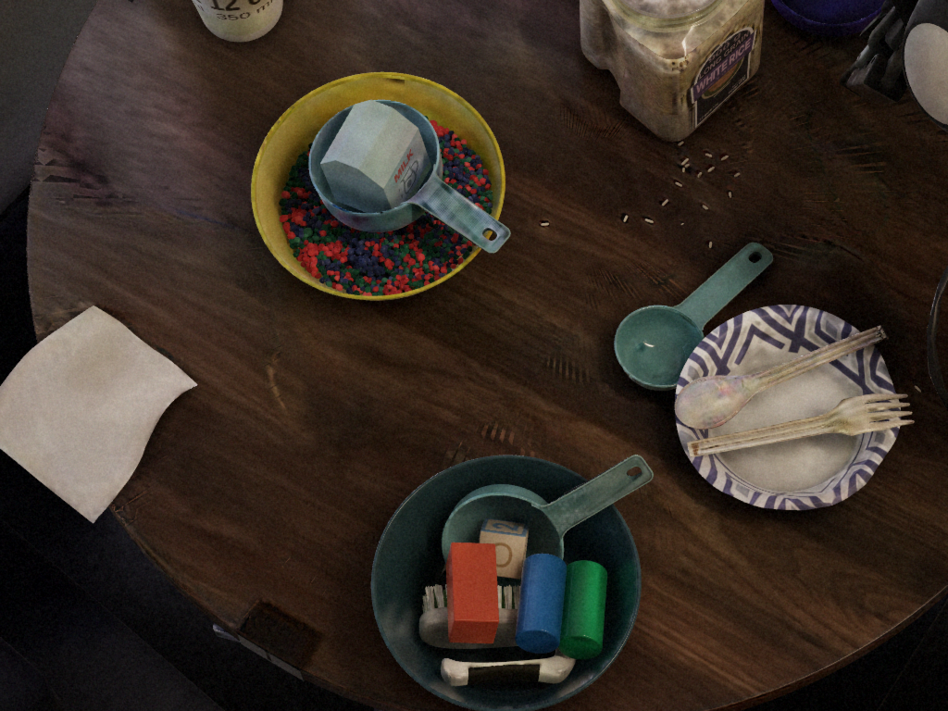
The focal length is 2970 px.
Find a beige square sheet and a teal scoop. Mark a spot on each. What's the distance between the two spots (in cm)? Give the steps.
Beige square sheet: pixel (87, 392), depth ~ 206.9 cm
Teal scoop: pixel (643, 355), depth ~ 205.9 cm
Offset across the image ~ 38.8 cm
Depth offset = 206.9 - 205.9 = 1.0 cm
Distance = sqrt(offset across the image**2 + depth offset**2) = sqrt(38.8**2 + 1.0**2) = 38.8 cm
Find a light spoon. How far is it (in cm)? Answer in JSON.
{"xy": [708, 402], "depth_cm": 199.5}
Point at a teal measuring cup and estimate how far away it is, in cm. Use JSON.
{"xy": [497, 499], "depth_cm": 198.9}
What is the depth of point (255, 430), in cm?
205.5
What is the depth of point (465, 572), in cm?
193.2
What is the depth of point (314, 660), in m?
1.990
